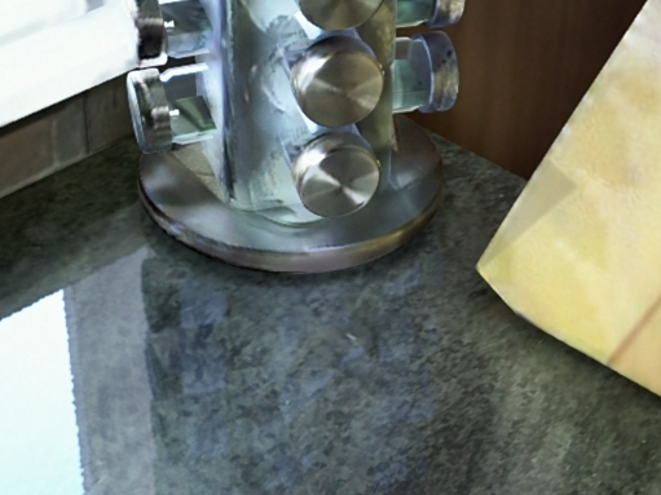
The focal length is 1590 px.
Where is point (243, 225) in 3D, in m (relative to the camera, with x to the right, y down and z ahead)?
(-0.049, -0.012, 0.889)

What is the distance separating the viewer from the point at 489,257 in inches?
33.46

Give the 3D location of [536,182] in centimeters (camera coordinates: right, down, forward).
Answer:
(10.3, -3.2, 79.9)

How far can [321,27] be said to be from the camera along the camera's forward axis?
2.576ft

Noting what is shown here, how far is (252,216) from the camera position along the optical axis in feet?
2.936

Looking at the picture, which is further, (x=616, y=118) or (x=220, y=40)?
(x=220, y=40)

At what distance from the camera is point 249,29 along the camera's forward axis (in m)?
0.829

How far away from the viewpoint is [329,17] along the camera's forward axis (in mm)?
783

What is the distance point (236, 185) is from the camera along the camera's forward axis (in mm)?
890

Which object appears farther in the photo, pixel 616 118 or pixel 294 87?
pixel 294 87

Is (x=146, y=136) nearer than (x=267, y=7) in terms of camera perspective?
No

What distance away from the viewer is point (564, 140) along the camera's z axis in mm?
772

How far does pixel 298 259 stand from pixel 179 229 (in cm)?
7.2

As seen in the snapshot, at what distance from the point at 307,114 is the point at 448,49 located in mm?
140

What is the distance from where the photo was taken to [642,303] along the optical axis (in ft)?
2.573

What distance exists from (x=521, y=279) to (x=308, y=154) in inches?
5.13

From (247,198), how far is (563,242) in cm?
18.8
